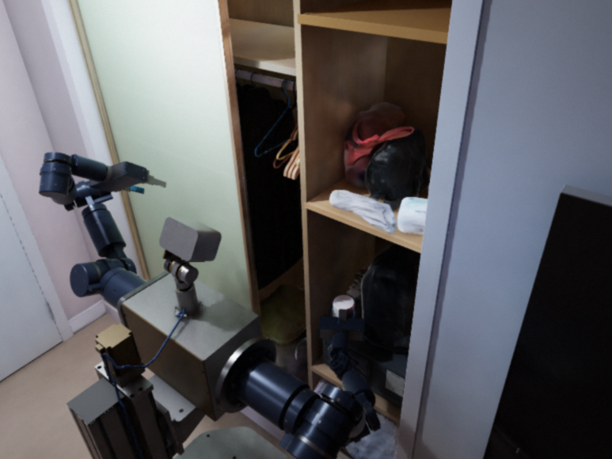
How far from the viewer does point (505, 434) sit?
1.205 metres

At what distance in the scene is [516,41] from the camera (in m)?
0.802

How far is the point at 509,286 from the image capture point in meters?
1.047

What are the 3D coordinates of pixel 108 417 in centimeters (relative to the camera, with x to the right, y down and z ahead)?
(-39.5, 37.6, 98.3)

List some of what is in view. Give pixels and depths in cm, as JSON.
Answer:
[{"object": "red bag", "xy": [376, 119], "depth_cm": 146.6}]

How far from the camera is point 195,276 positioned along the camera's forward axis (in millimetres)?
1043

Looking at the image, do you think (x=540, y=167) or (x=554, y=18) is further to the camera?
(x=540, y=167)

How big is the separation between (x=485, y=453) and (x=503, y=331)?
0.410m

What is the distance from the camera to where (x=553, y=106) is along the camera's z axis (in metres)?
0.812

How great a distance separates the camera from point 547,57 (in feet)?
2.566

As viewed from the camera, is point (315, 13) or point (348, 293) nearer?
point (315, 13)

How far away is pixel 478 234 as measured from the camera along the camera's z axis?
1.036 metres

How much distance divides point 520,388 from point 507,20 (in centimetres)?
82.6

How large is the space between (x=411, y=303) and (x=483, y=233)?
0.659m

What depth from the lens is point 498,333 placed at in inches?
44.45

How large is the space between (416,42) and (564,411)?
1142 millimetres

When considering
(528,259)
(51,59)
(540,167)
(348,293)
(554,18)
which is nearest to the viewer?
(554,18)

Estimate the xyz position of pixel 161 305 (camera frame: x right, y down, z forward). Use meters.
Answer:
(-0.338, 0.178, 1.131)
